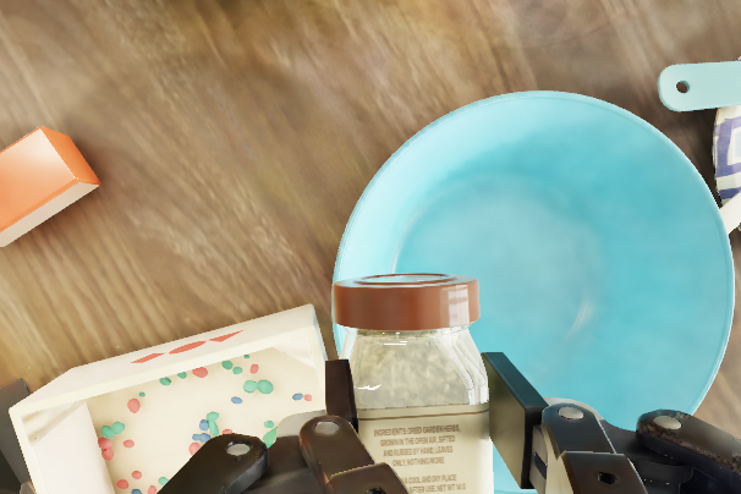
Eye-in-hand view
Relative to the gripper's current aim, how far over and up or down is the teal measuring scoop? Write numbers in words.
Right: sixteen centimetres, up: nine centimetres.
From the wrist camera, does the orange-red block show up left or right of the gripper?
Left.
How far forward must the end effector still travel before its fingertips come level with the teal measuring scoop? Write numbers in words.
Eleven centimetres.
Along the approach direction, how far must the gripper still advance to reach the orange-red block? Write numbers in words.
Twelve centimetres.
